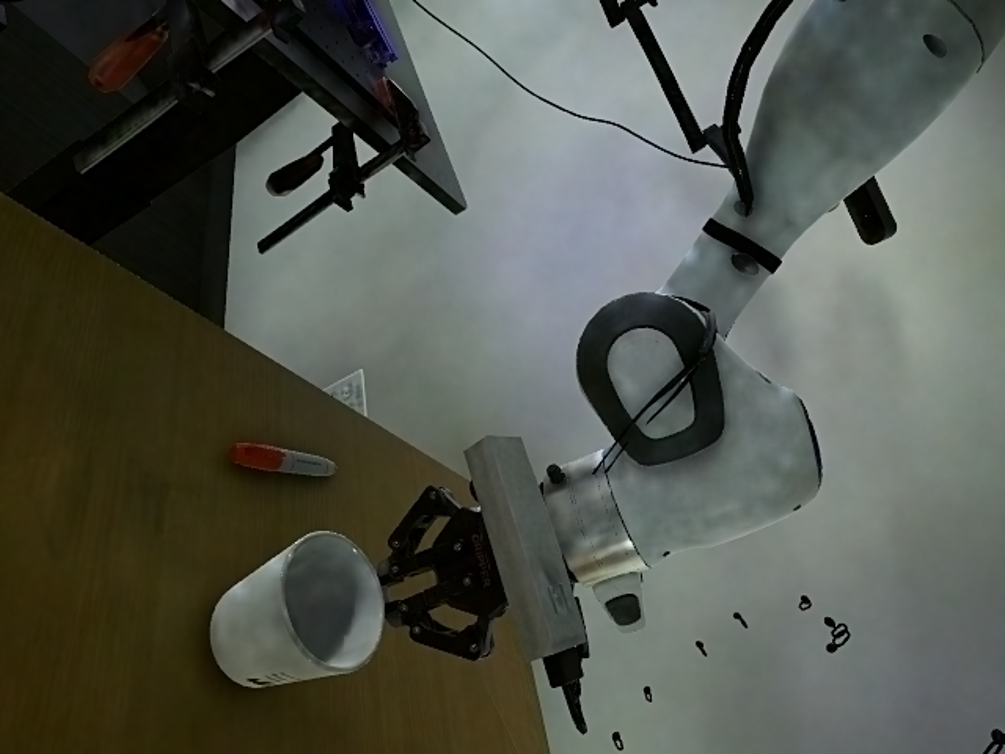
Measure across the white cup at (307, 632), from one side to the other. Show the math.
Physical size ~ 8.7 cm
Opposite edges: (261, 567), (336, 673)
Apparent size = sqrt((336 - 261)**2 + (673 - 567)**2) = 130 px
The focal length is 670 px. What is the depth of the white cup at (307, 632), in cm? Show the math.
Depth = focal length * physical size / apparent size = 670 * 8.7 / 130 = 44.8 cm
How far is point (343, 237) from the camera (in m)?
1.584
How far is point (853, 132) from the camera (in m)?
0.409
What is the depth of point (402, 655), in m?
0.665
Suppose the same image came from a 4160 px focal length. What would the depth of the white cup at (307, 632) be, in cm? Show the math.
Depth = focal length * physical size / apparent size = 4160 * 8.7 / 130 = 278.4 cm
